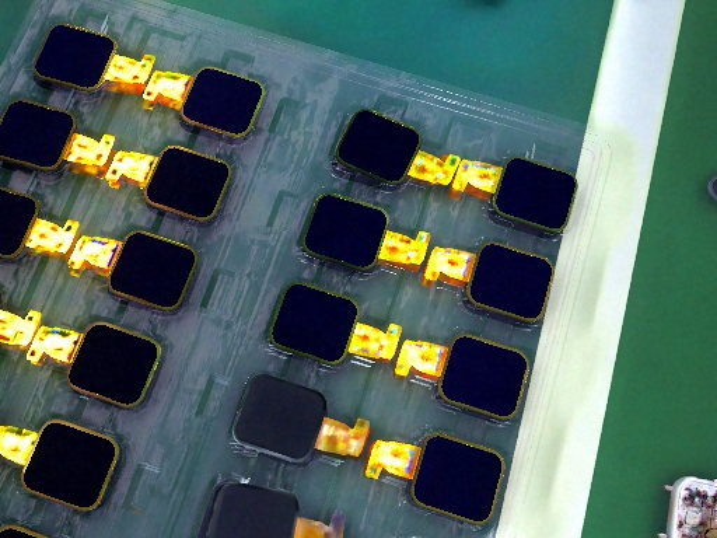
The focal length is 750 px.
Prompt: Give me the direct distance from the watch screen at (506, 275) to the clear plastic tray at (158, 444).
A: 18.8 cm
B: 5.5 cm
C: 3.0 cm
D: 10.1 cm
Response: A

Prompt: Range to the white rail at (622, 112)?
A: 168.5 cm
B: 41.5 cm
C: 20.6 cm
D: 83.6 cm
Response: B

Prompt: please estimate depth for the clear plastic tray at (158, 444)
A: 35.5 cm
B: 20.8 cm
Response: A

Prompt: How far apart, point to point, are the white rail at (622, 112) and the surface at (69, 426)?
A: 155.6 cm
B: 71.7 cm
C: 15.3 cm
D: 33.1 cm
Response: D

Prompt: What is the true 3D distance from the surface at (214, 199) to the surface at (614, 435)?
A: 12.3 cm
B: 23.3 cm
Response: B

Prompt: Depth estimate for the watch screen at (506, 275), please.
A: 37.8 cm
B: 71.0 cm
Response: A

Prompt: What is the depth value of the surface at (69, 426)?
A: 16.7 cm
B: 35.7 cm
C: 7.8 cm
Response: B

